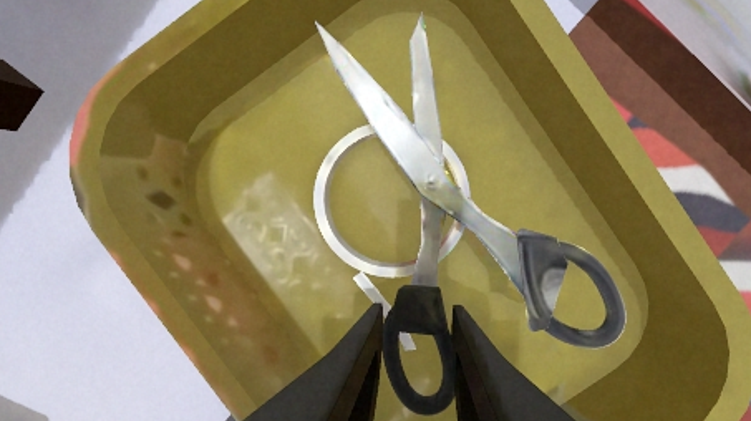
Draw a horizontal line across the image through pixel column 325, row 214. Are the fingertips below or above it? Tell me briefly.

In the image, the fingertips are below pixel column 325, row 214.

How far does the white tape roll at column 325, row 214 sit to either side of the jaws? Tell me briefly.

Roughly 4.9 cm left for the white tape roll at column 325, row 214.

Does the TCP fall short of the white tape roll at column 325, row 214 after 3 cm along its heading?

Yes

